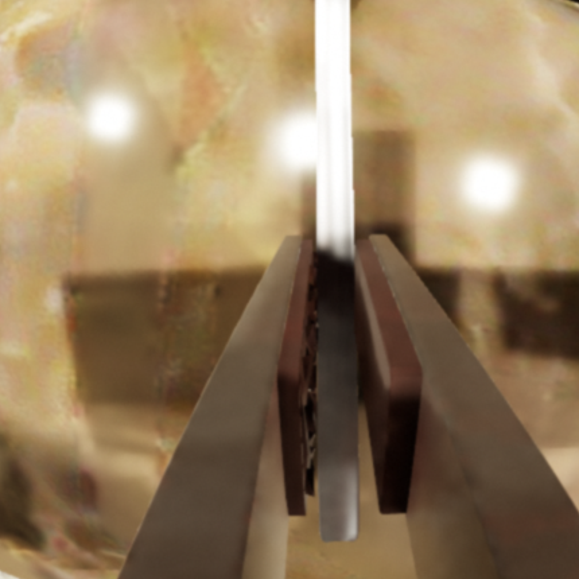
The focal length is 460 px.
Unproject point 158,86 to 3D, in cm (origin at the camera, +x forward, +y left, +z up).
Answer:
(11.2, 3.5, 5.4)

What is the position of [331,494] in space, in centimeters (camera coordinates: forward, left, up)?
(10.5, -1.0, -5.0)

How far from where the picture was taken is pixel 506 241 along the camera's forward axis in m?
0.12

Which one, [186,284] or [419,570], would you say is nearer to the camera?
[419,570]

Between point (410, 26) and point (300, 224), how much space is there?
0.06 m

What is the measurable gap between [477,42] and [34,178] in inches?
5.00

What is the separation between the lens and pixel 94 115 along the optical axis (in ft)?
0.38

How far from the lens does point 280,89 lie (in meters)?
0.11

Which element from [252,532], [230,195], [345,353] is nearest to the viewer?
[252,532]

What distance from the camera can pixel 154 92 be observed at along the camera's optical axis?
112 mm

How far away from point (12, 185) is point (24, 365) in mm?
57

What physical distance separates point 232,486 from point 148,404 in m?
0.12

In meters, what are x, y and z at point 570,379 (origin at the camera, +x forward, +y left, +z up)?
(0.122, -0.086, -0.026)

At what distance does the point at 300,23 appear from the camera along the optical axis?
106 millimetres

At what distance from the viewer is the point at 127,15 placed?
10.8 cm

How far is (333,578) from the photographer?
0.15 m

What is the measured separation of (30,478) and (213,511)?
0.16 metres

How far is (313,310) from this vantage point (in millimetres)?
64

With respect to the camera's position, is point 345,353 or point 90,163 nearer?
point 345,353

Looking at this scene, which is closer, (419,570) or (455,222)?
(419,570)

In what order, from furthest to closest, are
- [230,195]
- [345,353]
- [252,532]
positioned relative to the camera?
1. [230,195]
2. [345,353]
3. [252,532]

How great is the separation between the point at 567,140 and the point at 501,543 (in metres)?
0.12

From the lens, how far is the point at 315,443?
133mm
